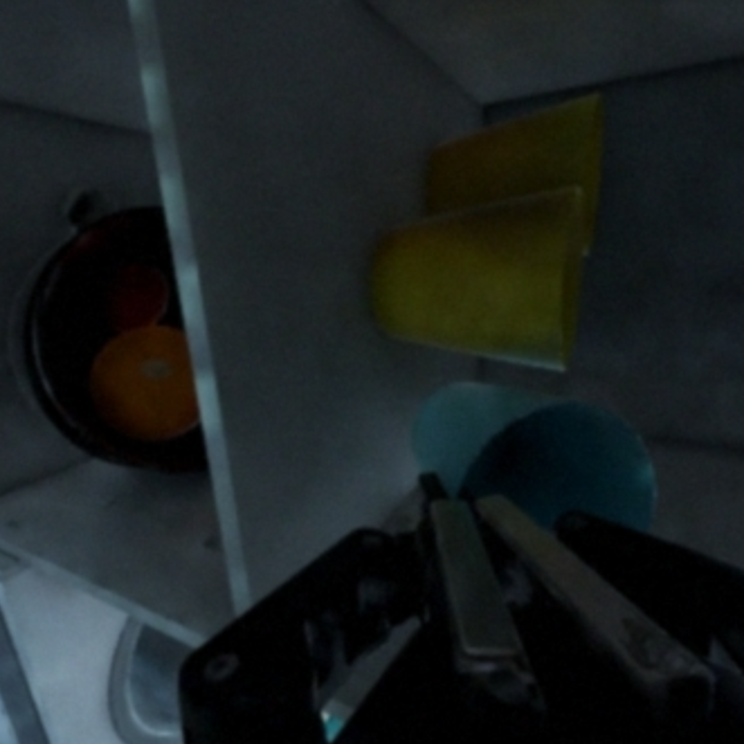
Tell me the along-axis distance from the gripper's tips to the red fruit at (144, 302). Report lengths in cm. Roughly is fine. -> About 15 cm, forward only.
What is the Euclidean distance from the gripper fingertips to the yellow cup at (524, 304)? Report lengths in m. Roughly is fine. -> Distance is 0.08 m.
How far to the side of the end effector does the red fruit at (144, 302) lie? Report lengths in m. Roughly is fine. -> Close to 0.16 m to the left.
